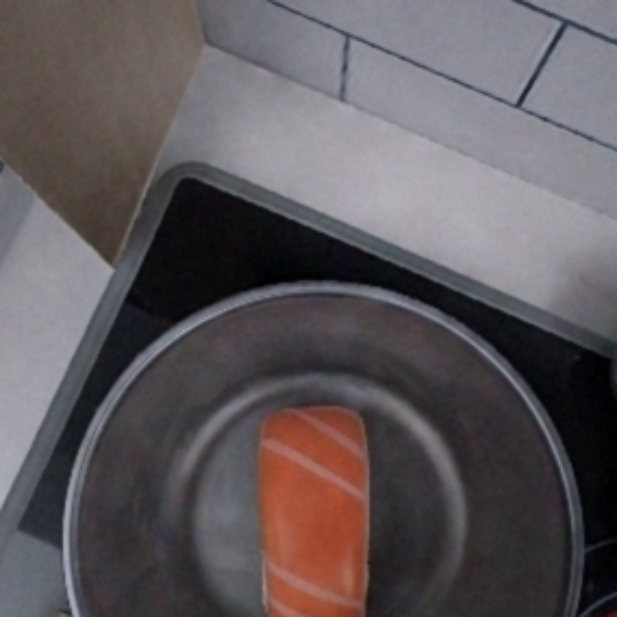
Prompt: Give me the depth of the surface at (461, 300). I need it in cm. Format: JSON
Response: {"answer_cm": 22.5}

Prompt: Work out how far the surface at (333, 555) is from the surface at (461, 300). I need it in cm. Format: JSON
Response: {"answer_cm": 8.8}

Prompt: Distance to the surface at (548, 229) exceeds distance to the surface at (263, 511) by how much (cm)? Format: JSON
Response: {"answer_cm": 5.1}

